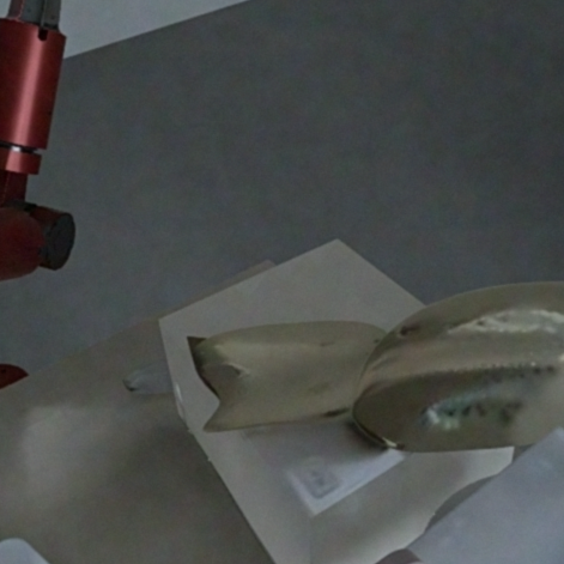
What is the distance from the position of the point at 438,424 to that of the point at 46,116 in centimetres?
53.9

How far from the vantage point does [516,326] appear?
2.466 ft

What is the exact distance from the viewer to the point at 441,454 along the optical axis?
75.2cm

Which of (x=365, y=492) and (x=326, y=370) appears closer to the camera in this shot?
(x=365, y=492)

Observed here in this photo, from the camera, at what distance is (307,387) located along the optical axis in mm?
783

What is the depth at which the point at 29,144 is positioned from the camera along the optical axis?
37.13 inches

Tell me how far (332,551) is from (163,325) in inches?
11.64

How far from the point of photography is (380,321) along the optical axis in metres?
0.863

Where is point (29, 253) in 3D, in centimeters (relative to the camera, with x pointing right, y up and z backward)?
(-24.6, 2.7, -85.8)

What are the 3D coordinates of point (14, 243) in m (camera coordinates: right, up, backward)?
(-0.252, 0.035, -0.830)

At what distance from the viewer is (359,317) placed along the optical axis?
87.1 centimetres

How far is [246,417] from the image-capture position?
76.3 centimetres

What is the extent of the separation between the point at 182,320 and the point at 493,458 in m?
0.338

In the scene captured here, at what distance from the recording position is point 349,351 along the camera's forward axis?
817 mm

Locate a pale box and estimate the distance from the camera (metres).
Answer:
(546, 563), 0.563 metres

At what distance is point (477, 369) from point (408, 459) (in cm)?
9.5
